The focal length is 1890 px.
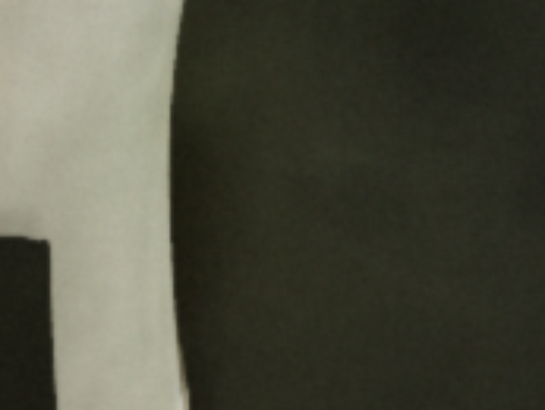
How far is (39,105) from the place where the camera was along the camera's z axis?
0.094 meters

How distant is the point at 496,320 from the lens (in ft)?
0.929

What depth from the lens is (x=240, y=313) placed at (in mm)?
285

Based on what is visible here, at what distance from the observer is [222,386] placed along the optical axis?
0.949 ft

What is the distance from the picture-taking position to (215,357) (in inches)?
11.32

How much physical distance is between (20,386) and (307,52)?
0.572 ft

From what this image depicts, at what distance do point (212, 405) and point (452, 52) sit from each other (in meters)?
0.066

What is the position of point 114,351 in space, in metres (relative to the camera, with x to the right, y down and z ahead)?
(-0.008, 0.008, 0.101)

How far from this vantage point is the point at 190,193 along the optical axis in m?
0.279

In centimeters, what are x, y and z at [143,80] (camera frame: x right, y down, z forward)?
(-0.7, -0.6, 9.7)

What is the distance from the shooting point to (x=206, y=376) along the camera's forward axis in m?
0.289

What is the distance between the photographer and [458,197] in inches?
10.90

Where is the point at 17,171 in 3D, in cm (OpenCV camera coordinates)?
(-1.3, -0.2, 9.5)

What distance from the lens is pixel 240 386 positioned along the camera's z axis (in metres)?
0.289
